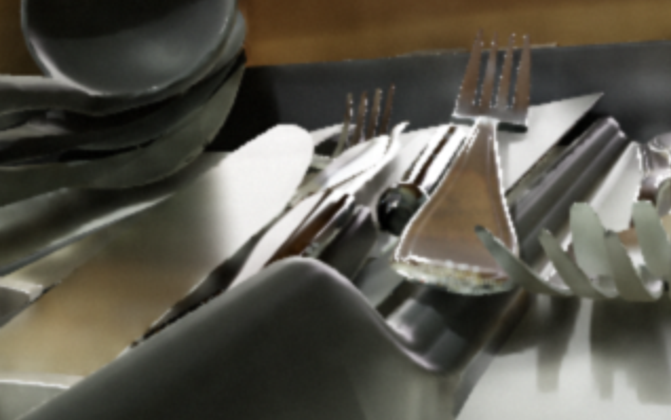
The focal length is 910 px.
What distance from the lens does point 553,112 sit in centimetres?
32.6

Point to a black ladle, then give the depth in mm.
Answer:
(176, 15), 378 mm

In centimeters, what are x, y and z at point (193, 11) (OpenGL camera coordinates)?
(-5.9, 8.3, -37.5)

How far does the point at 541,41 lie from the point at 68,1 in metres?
0.23

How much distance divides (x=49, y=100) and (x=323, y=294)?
205 millimetres

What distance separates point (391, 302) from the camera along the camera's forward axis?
19.8 cm

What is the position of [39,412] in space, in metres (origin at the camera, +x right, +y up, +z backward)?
(-0.026, -0.017, -0.084)

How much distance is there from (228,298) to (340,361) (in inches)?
0.76

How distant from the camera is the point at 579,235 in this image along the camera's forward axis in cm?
14.1

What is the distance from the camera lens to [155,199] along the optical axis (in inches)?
13.02

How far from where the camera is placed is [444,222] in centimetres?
18.9

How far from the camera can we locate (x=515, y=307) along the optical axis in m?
0.18

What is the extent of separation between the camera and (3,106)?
274mm

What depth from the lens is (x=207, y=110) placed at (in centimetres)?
34.7
